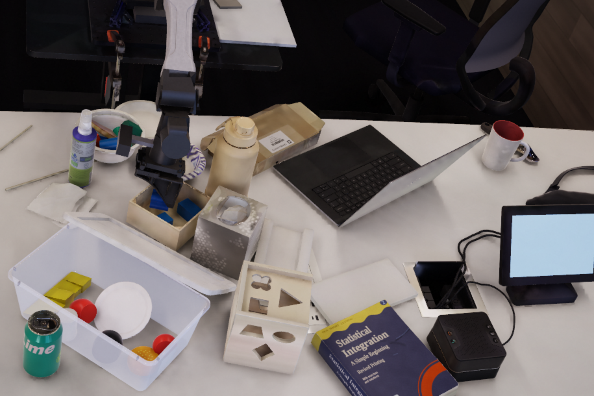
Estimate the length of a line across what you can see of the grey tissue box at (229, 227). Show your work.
Real size ≈ 16.8 cm
Edge pixels: (212, 270), (243, 195)
Apparent size = √((243 - 212)² + (270 - 195)²) = 81 px
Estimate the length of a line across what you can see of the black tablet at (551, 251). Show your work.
Real size ≈ 22.7 cm
Edge pixels: (551, 204), (551, 303)
Apparent size = 303 - 204 = 99 px
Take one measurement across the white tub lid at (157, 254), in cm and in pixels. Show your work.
Real size ≈ 34.4 cm
Edge pixels: (75, 211), (227, 292)
Apparent size = √((227 - 75)² + (292 - 211)²) = 172 px
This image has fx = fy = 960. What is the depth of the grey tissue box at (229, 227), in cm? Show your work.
Depth = focal length × real size / apparent size = 960 × 16.8 / 81 = 199.1 cm
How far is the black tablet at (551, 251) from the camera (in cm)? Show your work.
Depth = focal length × real size / apparent size = 960 × 22.7 / 99 = 220.1 cm
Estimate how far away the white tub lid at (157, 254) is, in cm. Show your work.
Depth = focal length × real size / apparent size = 960 × 34.4 / 172 = 192.0 cm
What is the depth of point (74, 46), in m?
2.219
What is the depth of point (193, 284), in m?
1.778
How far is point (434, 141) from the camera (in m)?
2.532
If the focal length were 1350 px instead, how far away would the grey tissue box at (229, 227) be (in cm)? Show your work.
Depth = focal length × real size / apparent size = 1350 × 16.8 / 81 = 280.0 cm
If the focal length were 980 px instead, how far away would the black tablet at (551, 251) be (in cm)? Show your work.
Depth = focal length × real size / apparent size = 980 × 22.7 / 99 = 224.7 cm
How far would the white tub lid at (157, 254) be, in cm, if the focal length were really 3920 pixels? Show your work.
Depth = focal length × real size / apparent size = 3920 × 34.4 / 172 = 784.0 cm
